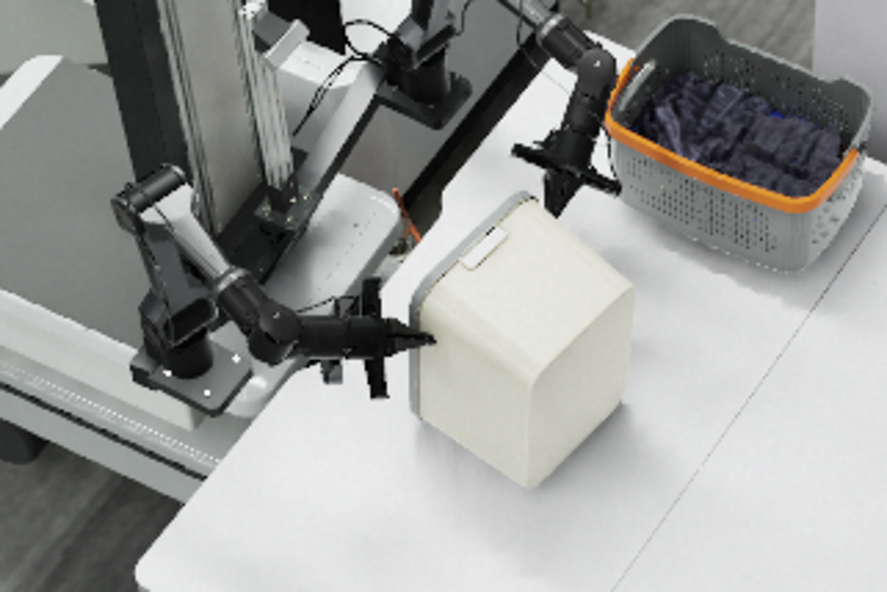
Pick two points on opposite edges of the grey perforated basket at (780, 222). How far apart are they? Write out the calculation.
Actual size ≈ 30.5 cm
Opposite edges: (696, 240), (770, 53)
Apparent size = √((770 − 696)² + (240 − 53)²) = 201 px
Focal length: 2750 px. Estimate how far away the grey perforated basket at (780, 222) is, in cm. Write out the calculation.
Depth = focal length × actual size ÷ apparent size = 2750 × 30.5 ÷ 201 = 417.3 cm
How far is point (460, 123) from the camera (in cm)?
516.4
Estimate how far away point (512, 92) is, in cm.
532.6
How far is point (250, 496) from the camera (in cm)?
390.8
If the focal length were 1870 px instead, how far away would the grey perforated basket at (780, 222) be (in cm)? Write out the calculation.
Depth = focal length × actual size ÷ apparent size = 1870 × 30.5 ÷ 201 = 283.8 cm
